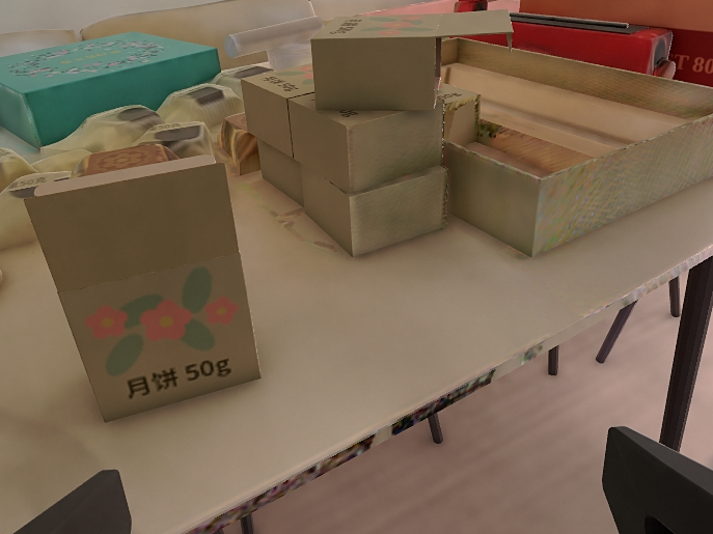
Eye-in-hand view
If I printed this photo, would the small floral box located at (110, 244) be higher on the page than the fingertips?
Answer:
Yes.
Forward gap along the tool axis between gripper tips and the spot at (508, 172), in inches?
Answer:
Counting only the direction the gripper points, the spot at (508, 172) is ahead of the jaw tips by 12.7 in.
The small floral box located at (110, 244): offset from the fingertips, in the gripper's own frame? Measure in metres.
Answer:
The hand-frame displacement from the fingertips to the small floral box located at (110, 244) is 0.108 m to the left, 0.022 m down and 0.164 m forward.
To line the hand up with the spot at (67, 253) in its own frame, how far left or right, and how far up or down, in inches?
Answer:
In the tool frame, pointing the fingers straight at the spot at (67, 253) calls for a shift of 4.9 in to the left and 0.9 in down.
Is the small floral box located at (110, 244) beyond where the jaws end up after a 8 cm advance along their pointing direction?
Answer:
Yes.
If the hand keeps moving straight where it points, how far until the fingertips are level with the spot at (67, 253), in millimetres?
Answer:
In the pointing direction, the distance still to close between the jaws and the spot at (67, 253) is 158 mm.
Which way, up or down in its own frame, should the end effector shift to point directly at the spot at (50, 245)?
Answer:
In the gripper's own frame, pointing straight at the spot at (50, 245) requires the gripper to move down.
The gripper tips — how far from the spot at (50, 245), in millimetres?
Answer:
The gap from the gripper tips to the spot at (50, 245) is around 204 mm.
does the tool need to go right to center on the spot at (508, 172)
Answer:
Yes.
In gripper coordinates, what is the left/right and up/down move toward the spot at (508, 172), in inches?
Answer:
The in-plane displacement from the gripper axis to the spot at (508, 172) amounts to 4.8 in to the right and 1.3 in down.
